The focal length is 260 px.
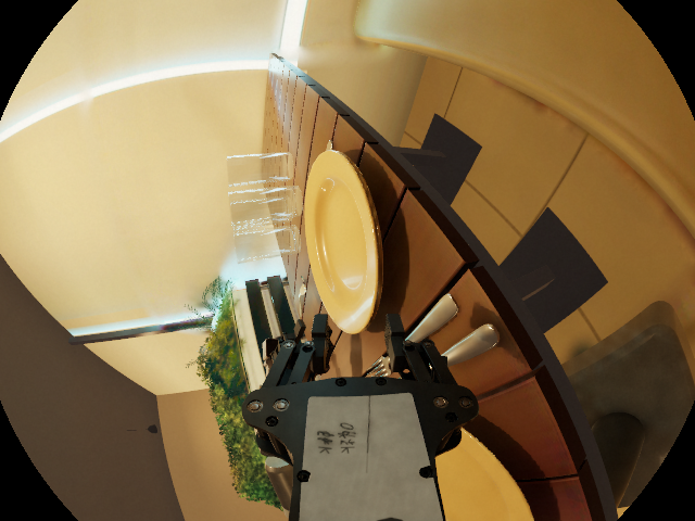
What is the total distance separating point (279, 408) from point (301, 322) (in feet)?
0.848

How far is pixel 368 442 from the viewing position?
70 millimetres

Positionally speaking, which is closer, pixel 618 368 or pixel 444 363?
pixel 444 363

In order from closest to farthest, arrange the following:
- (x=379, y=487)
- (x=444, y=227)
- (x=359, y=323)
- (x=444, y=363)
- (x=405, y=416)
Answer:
(x=379, y=487)
(x=405, y=416)
(x=444, y=363)
(x=444, y=227)
(x=359, y=323)

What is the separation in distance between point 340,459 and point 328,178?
0.297 meters

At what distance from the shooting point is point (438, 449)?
0.081 meters

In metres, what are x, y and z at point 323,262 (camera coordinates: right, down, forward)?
(-0.037, 0.002, 0.393)

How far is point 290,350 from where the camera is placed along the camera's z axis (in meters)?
0.118

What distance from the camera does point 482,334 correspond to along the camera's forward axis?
0.486 ft

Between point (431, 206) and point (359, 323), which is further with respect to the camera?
point (359, 323)

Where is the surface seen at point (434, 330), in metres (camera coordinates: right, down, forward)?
(0.070, 0.056, 0.195)

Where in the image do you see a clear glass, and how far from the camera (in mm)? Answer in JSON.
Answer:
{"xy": [253, 165], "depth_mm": 509}

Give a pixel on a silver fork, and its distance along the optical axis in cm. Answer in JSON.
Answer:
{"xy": [437, 320], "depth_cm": 19.1}

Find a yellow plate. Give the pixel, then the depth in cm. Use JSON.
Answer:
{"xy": [370, 203], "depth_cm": 22.0}

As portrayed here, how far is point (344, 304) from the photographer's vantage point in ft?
1.086

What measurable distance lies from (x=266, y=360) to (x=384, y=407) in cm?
41.8

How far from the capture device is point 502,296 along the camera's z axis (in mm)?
154

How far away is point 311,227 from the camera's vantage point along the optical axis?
39.8 centimetres

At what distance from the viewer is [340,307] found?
1.107ft

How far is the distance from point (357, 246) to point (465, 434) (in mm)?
216
